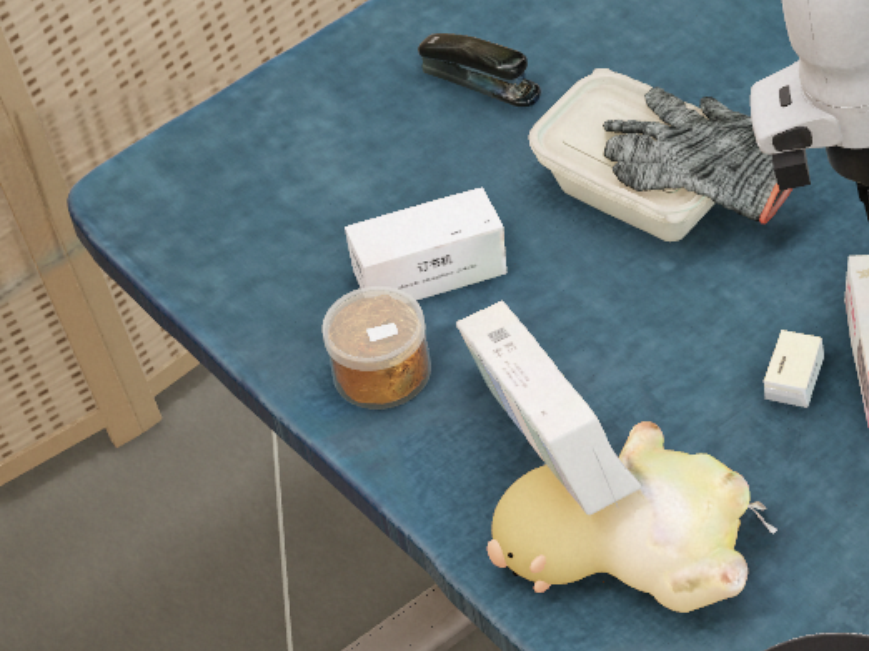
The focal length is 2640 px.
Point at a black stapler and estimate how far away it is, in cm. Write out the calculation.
Position in the image: (476, 74)
Edges: (421, 43), (539, 87)
Size in pixels = √((539 - 421)² + (87 - 43)²) = 126 px
Actual size ≈ 12.0 cm
Depth = focal length × actual size / size in pixels = 2640 × 12.0 / 126 = 251.4 cm
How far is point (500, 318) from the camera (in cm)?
219.8
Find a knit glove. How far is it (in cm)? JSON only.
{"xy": [721, 142], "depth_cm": 232.2}
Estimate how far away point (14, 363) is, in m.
3.028
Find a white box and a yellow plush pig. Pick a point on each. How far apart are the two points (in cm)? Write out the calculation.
White box: at (455, 257), depth ≈ 230.4 cm
Yellow plush pig: at (535, 516), depth ≈ 206.4 cm
Gap in the image plane ≈ 21.9 cm
Depth gap = 230.4 - 206.4 = 24.0 cm
Distance = √(gap in the image plane² + depth gap²) = √(21.9² + 24.0²) = 32.5 cm
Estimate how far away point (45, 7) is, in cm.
275.6
